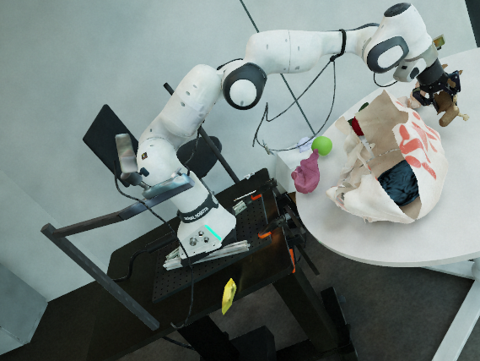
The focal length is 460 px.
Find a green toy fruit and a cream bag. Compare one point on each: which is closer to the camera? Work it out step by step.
Green toy fruit: at (321, 142), depth ≈ 164.7 cm
Cream bag: at (363, 183), depth ≈ 117.3 cm
Depths: 117.3 < 164.7
Answer: cream bag
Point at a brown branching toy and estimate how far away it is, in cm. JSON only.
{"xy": [450, 107], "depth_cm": 135.2}
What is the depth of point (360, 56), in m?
1.30
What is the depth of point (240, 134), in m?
2.78
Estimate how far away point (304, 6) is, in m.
2.33
